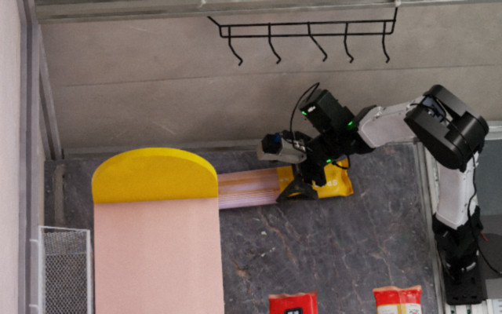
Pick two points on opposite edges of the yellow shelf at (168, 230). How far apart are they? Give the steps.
Real size ≈ 20.9 cm
Edge pixels: (94, 233), (219, 229)
Size in pixels = √((219 − 94)² + (233 − 229)²) = 125 px
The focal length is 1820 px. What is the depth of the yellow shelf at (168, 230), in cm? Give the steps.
Distance = focal length × real size ÷ size in pixels = 1820 × 20.9 ÷ 125 = 304.3 cm
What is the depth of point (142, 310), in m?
2.97
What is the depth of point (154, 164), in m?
2.98
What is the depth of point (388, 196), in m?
3.55
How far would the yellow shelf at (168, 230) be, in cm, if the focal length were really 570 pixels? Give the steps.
Distance = focal length × real size ÷ size in pixels = 570 × 20.9 ÷ 125 = 95.3 cm
